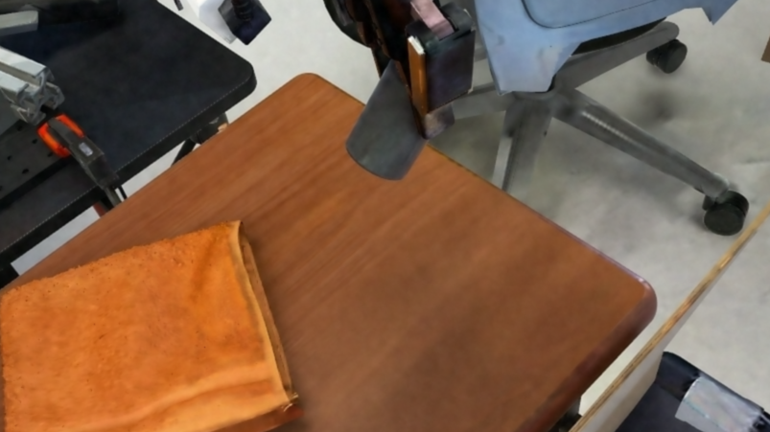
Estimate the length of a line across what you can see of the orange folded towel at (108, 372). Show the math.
Physical size ≈ 17.2 cm
Edges: (4, 406), (274, 320)
Size in the image = sqrt((274 - 4)^2 + (406 - 320)^2) = 283 px
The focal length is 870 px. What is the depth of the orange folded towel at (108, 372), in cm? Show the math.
Depth = focal length * physical size / size in the image = 870 * 17.2 / 283 = 52.9 cm
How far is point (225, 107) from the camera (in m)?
0.792
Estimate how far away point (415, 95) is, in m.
0.446
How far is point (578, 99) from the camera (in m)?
1.484
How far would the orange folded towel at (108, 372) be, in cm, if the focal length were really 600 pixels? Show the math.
Depth = focal length * physical size / size in the image = 600 * 17.2 / 283 = 36.5 cm
